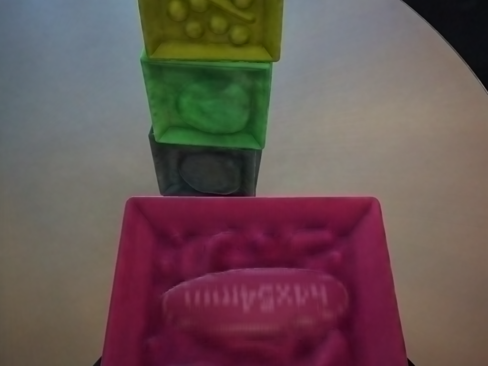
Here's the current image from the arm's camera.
<question>How close are the fingertips to the green block at [211, 93], distance-wise? (in m)</question>
<answer>0.134</answer>
